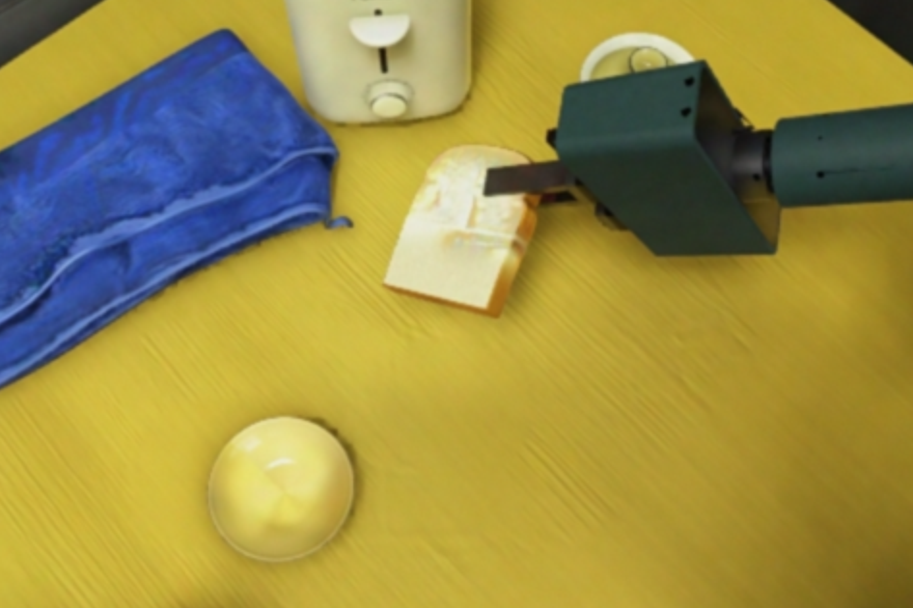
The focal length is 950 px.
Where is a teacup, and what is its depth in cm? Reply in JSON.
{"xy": [655, 39], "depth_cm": 70.8}
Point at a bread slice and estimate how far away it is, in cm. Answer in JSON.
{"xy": [460, 234], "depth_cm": 58.8}
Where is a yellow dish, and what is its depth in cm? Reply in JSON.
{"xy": [276, 485], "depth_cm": 64.2}
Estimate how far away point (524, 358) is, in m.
0.680
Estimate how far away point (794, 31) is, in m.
0.783
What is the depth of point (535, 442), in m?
0.657
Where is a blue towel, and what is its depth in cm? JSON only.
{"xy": [205, 161], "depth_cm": 70.3}
